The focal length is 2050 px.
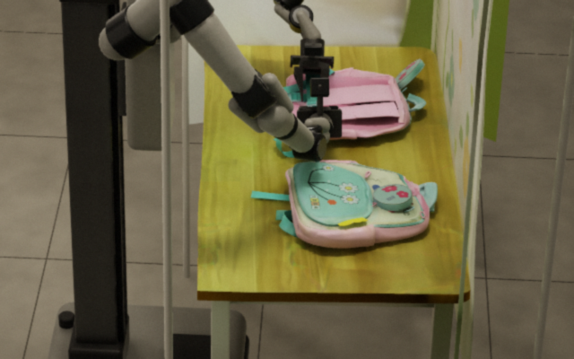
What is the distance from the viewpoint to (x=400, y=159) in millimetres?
4720

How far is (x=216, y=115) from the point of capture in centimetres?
485.5

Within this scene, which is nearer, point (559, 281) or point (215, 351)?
point (215, 351)

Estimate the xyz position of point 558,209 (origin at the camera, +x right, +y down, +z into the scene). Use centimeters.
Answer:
(53.0, 5.9, 400.8)

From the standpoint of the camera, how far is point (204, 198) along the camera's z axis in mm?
4572

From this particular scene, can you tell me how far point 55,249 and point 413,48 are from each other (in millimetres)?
1201

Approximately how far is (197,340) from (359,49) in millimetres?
828

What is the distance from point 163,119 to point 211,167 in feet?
2.169

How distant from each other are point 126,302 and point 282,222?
58.0 centimetres

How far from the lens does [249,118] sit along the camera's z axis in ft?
14.012

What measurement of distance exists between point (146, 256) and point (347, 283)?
139.3 centimetres

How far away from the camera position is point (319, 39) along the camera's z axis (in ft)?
15.784

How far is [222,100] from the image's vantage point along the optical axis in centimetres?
490.8

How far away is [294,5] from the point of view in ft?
15.852

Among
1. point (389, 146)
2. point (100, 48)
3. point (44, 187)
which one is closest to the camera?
point (100, 48)

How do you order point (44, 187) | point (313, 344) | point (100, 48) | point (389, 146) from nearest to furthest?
1. point (100, 48)
2. point (389, 146)
3. point (313, 344)
4. point (44, 187)

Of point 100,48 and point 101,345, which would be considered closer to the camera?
point 100,48

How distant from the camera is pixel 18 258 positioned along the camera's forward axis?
5.604m

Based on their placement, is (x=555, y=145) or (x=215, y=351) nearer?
(x=215, y=351)

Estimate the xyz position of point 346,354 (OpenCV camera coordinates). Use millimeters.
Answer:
(154, 453, 5296)

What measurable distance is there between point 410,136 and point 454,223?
0.351m

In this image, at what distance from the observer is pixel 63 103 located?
6253 millimetres

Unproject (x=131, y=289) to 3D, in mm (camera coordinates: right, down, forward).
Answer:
(-417, 295, 5502)
